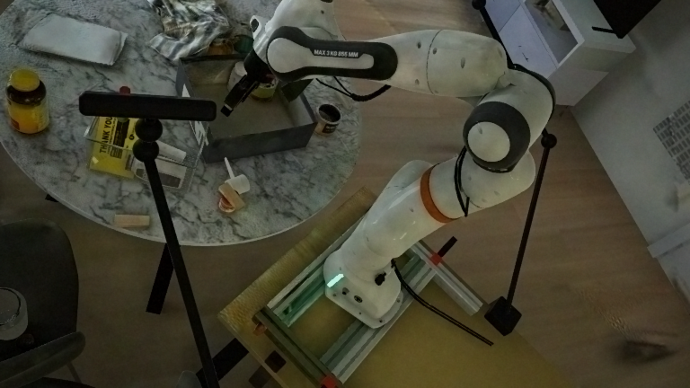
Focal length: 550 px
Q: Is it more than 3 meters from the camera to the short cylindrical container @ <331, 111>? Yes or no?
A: No.
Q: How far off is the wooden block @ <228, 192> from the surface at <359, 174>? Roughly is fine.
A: Around 1.3 meters, point to point.
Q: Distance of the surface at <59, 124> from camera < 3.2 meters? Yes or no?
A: Yes.
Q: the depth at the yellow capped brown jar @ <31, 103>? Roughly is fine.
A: Looks like 1.2 meters.
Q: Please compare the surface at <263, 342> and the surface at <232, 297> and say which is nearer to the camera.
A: It's the surface at <263, 342>.
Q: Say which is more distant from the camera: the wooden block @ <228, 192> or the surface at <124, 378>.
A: Probably the surface at <124, 378>.
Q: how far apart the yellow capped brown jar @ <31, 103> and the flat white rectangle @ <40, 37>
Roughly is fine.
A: It's about 0.3 meters.
